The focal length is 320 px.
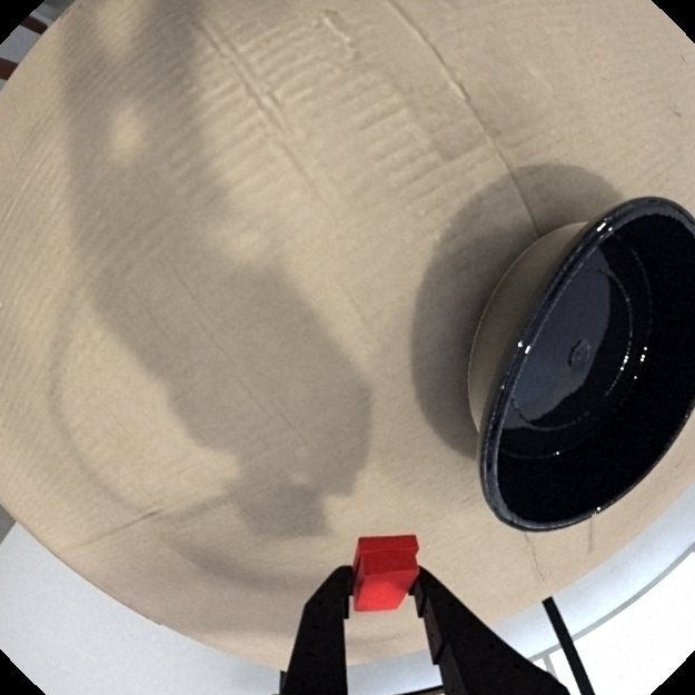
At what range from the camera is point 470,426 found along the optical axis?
0.13 metres

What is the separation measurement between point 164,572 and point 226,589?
0.171 ft

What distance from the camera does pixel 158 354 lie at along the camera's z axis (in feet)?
0.36

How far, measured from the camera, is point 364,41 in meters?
0.07

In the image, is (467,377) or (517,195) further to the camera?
(467,377)

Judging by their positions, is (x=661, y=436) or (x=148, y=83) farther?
(x=661, y=436)

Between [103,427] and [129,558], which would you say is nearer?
[103,427]

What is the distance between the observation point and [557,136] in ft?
0.28

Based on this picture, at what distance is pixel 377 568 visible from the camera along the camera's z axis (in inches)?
3.10

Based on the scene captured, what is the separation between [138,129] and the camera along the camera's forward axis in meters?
0.08

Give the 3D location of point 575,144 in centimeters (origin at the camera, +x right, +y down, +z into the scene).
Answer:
(9.3, -8.3, 8.7)

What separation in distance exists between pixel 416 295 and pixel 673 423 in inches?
6.17

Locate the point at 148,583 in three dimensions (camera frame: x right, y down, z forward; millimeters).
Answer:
(-177, 210, 188)

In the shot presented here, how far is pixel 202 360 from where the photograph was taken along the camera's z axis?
0.372 feet

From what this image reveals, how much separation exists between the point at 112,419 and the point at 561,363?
8.32 inches

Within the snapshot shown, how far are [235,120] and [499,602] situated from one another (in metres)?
0.42

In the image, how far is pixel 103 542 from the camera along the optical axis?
0.540 ft
